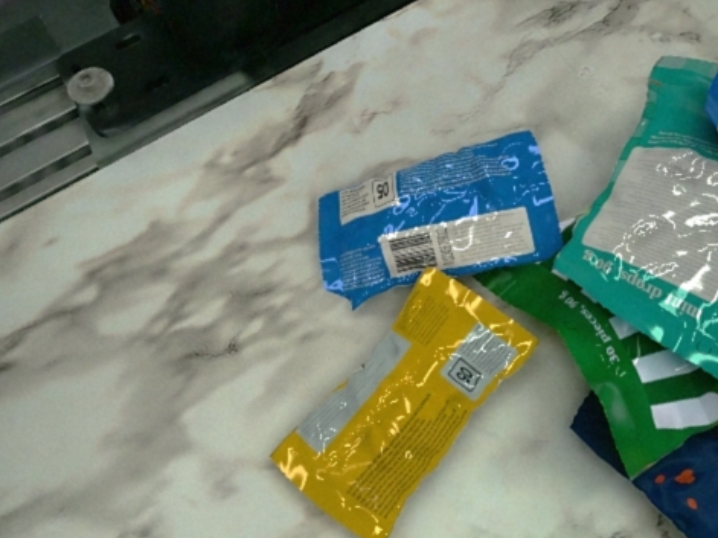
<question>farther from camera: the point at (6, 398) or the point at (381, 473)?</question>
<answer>point at (6, 398)</answer>
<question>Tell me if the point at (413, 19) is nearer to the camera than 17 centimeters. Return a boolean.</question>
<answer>False</answer>
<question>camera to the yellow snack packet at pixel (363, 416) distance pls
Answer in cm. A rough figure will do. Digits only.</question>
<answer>25</answer>
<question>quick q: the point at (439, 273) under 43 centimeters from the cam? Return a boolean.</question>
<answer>True</answer>
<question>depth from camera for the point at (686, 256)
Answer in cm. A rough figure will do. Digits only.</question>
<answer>23</answer>
